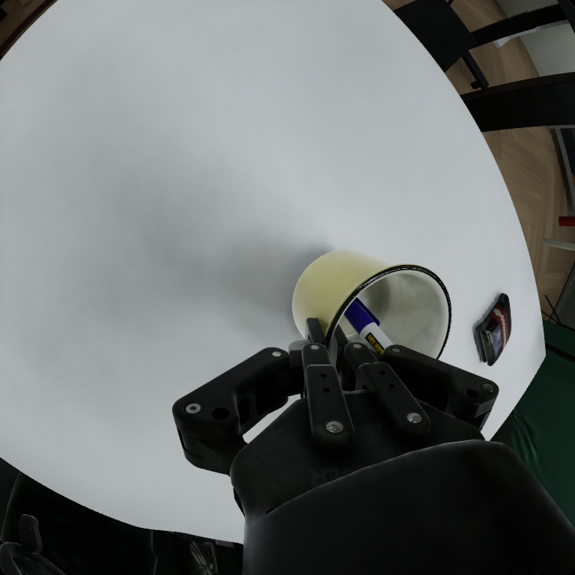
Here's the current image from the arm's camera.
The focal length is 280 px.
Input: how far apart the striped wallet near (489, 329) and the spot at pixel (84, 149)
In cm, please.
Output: My estimate is 53.7 centimeters.
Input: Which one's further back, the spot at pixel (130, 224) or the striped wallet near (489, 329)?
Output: the striped wallet near (489, 329)
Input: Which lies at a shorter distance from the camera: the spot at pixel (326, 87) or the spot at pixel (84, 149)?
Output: The spot at pixel (84, 149), it seems.
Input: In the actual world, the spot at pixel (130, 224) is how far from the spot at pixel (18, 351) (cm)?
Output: Close to 18.9 centimeters.
